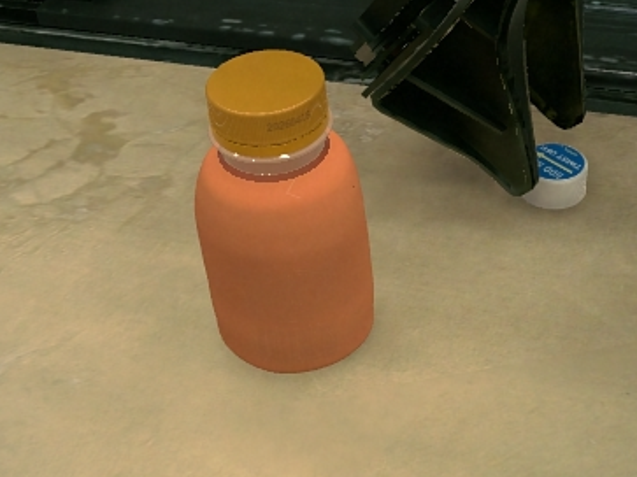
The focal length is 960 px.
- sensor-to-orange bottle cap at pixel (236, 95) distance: 12.0 inches
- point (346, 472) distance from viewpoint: 13.2 inches
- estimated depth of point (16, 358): 15.2 inches
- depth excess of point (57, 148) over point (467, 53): 4.5 inches
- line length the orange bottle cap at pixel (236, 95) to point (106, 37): 12.8 inches
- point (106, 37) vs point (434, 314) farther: point (106, 37)
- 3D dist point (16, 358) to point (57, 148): 5.6 inches
